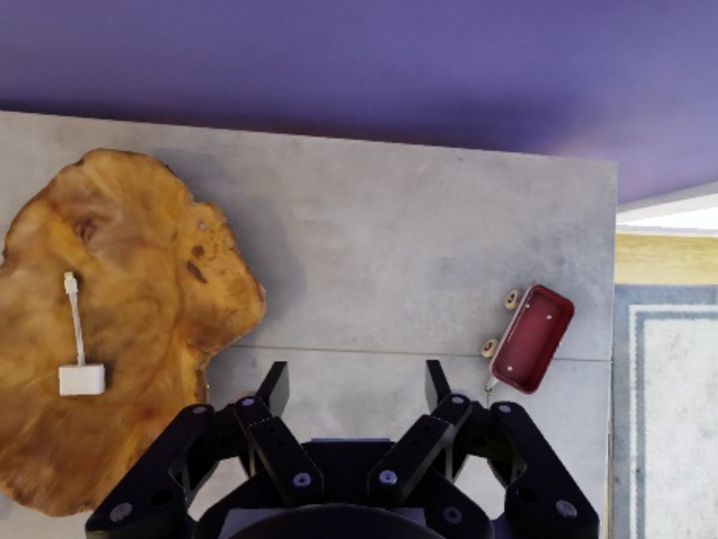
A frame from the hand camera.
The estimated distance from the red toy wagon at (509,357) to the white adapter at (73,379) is 0.417 meters.
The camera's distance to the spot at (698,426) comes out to 1.162 meters.
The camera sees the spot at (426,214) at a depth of 0.380 meters.
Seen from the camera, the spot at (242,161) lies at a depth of 0.374 meters.
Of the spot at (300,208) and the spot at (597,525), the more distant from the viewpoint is the spot at (300,208).
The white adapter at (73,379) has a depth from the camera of 0.344 meters.
